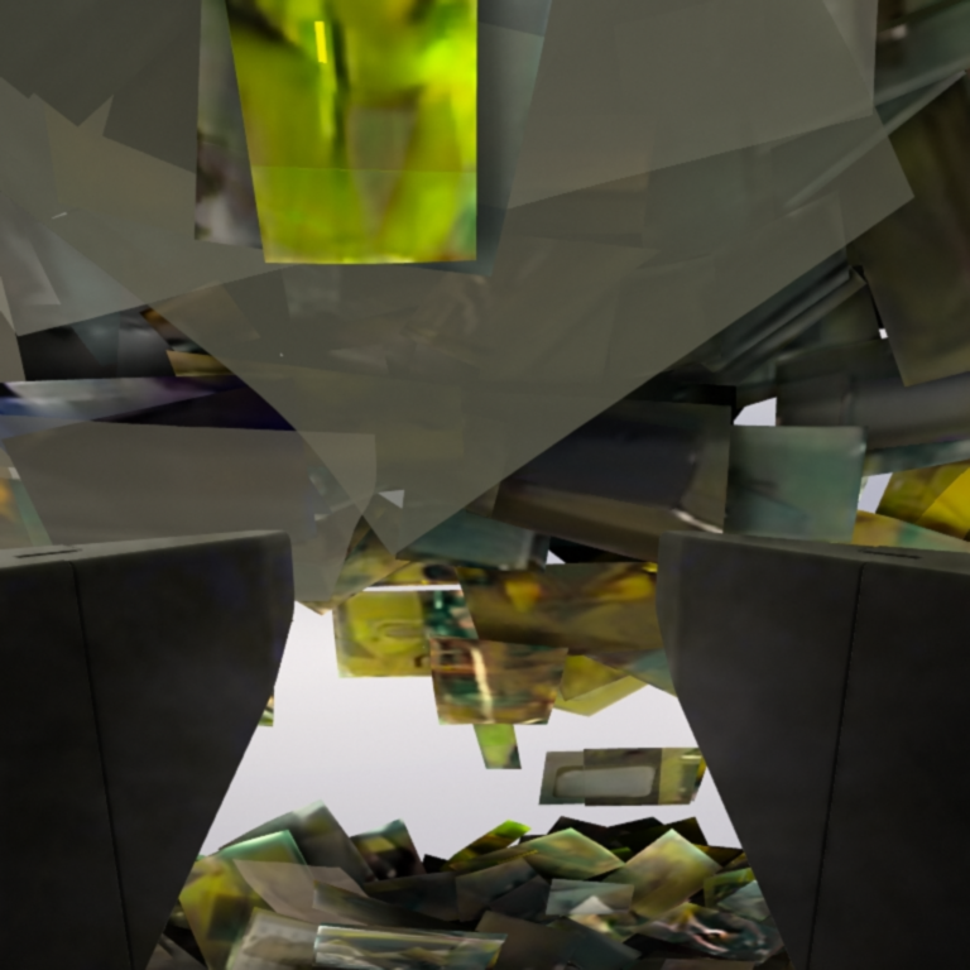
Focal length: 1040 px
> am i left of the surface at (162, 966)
No.
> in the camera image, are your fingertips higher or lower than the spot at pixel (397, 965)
Higher.
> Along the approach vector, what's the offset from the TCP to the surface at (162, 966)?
About 11.6 cm.
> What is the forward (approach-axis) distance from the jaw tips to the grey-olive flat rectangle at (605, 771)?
About 11.9 cm.
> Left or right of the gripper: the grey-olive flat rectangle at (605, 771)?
Right.
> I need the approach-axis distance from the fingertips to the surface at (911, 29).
About 2.9 cm.
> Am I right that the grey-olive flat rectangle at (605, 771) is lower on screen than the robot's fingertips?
Yes.
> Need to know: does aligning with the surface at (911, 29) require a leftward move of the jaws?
No.
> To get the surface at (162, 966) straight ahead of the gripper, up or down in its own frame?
Down.
